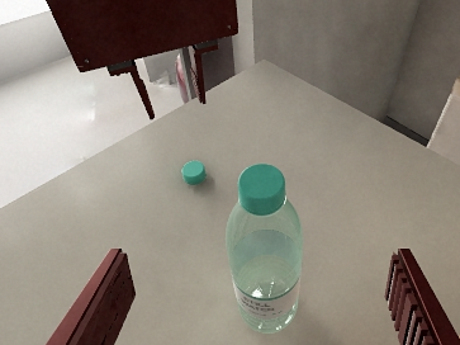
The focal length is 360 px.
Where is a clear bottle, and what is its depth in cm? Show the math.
Position in the image: (268, 274)
Endpoints: (230, 268), (301, 262)
Apparent size = sqrt((301 - 230)^2 + (268 - 262)^2) = 71 px
Real size ≈ 5.7 cm
Distance from the camera = focal length * real size / apparent size = 360 * 5.7 / 71 = 28.9 cm
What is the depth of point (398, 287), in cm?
11.7
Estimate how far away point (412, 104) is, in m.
1.507
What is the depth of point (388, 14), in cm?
116.4
